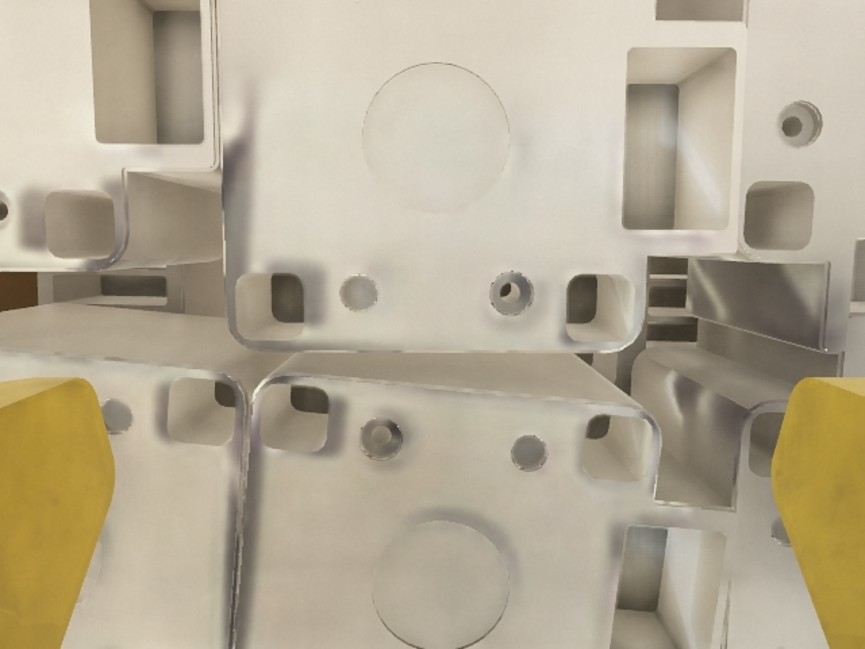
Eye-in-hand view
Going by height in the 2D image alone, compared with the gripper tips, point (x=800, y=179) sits higher.
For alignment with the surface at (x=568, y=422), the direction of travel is right.
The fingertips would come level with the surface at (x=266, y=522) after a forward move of 0.8 inches.
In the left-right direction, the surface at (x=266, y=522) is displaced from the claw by 1.0 inches left.
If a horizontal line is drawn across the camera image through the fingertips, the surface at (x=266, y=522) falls below it.
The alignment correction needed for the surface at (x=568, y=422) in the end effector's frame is 0.7 inches right and 0.7 inches down.
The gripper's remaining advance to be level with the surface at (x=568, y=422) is 1.0 inches.
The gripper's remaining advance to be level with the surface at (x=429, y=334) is 1.2 inches.
